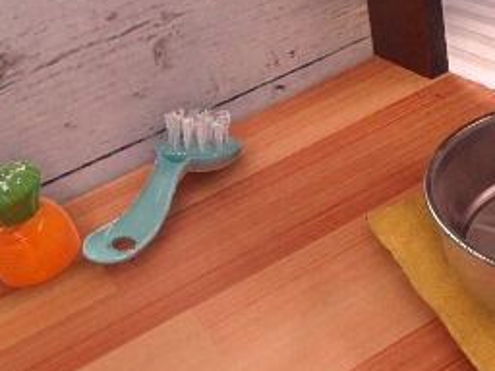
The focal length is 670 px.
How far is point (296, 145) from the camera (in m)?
0.319
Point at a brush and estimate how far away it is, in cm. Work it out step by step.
Pixel: (173, 159)
Edges: (82, 252), (227, 110)
Apparent size = √((227 - 82)² + (252 - 110)²) = 203 px
Actual size ≈ 9.2 cm
Depth = focal length × actual size / apparent size = 670 × 9.2 / 203 = 30.4 cm
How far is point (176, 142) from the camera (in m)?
0.306
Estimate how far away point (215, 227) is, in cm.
28.3
